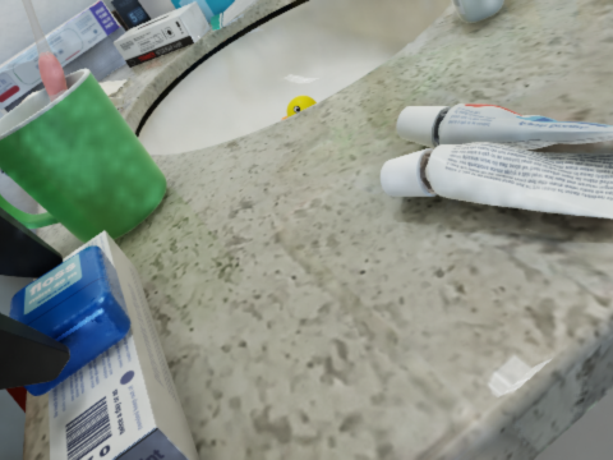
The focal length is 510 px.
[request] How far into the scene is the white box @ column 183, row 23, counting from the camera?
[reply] approximately 65.6 cm
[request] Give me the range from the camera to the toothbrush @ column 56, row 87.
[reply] approximately 31.0 cm
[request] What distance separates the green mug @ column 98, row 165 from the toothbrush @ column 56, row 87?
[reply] approximately 6.6 cm
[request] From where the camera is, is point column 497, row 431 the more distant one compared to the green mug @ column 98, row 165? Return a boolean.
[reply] false
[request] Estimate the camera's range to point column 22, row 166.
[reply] approximately 27.6 cm
